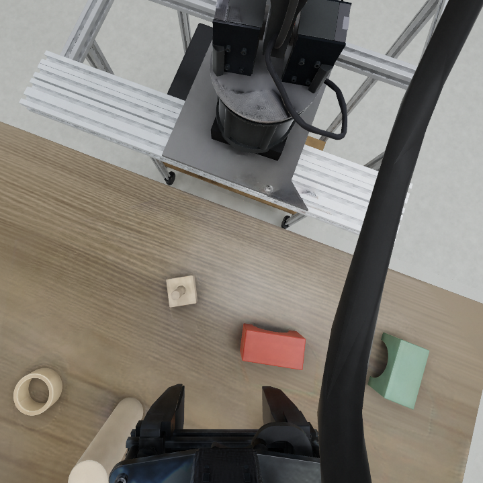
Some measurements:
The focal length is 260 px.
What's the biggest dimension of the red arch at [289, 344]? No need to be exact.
approx. 6 centimeters
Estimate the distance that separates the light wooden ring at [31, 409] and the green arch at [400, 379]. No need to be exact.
approx. 37 centimeters
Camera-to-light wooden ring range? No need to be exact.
approx. 27 centimeters
